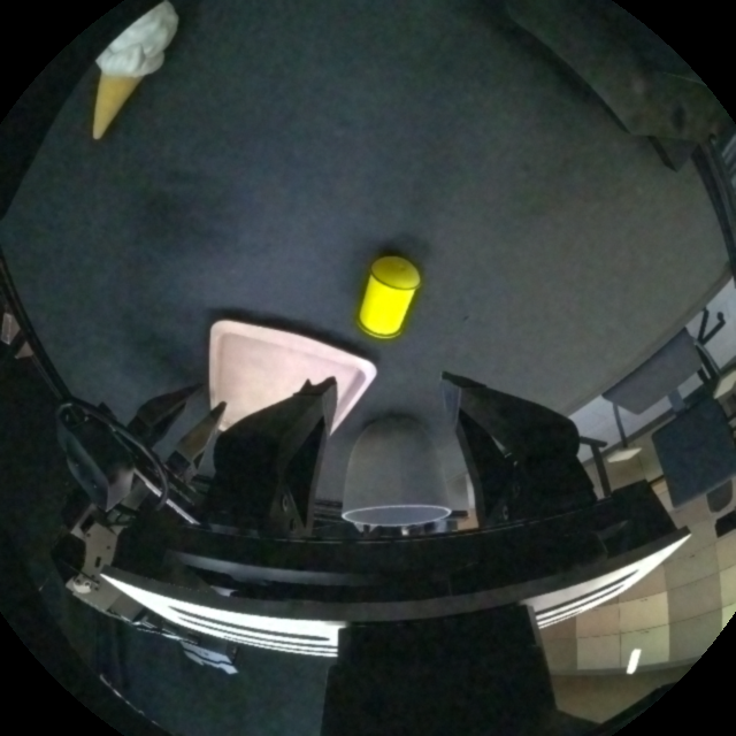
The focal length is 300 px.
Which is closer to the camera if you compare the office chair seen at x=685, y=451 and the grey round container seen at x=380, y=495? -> the grey round container
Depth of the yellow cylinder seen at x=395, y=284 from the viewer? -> 17.0 cm
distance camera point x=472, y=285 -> 20.6 cm
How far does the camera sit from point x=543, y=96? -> 9.7 cm
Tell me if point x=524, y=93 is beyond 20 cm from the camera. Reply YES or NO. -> NO
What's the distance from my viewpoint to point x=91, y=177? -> 11.8 cm
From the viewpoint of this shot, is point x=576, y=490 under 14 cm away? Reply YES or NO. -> YES
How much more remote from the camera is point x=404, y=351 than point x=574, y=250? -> 9.0 cm
